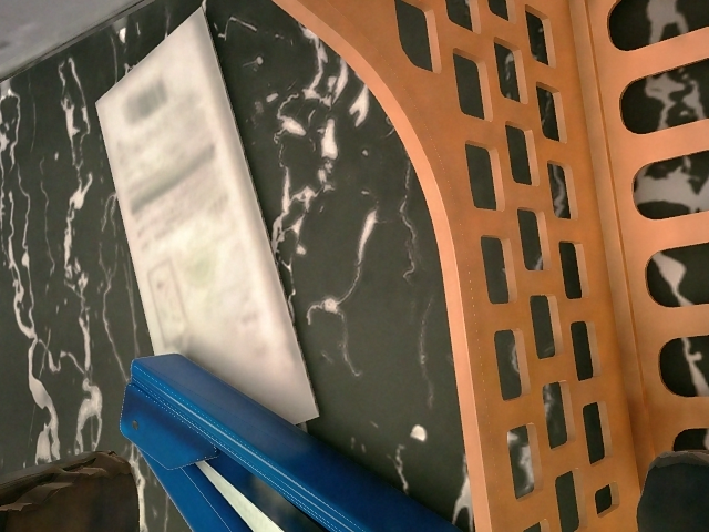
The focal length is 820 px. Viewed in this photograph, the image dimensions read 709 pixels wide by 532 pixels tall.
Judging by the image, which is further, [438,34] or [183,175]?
[183,175]

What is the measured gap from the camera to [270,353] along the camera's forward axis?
1.031ft

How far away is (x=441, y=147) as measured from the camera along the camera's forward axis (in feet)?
0.55

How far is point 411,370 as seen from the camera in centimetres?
27.8

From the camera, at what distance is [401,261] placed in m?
0.28

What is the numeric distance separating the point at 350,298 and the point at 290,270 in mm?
31

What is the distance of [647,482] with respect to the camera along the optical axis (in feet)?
0.30

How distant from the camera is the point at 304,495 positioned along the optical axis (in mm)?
265

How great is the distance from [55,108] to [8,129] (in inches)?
1.84

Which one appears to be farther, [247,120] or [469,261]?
[247,120]

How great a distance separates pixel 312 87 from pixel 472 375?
0.571 feet

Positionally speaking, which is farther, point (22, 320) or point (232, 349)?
point (22, 320)

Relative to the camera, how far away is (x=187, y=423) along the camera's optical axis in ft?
0.99

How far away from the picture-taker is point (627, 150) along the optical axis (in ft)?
0.75

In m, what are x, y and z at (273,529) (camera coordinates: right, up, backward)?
(-0.028, -0.091, -0.284)

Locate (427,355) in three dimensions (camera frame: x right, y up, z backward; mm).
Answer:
(24, -30, -274)

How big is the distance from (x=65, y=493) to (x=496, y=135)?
14.1 cm
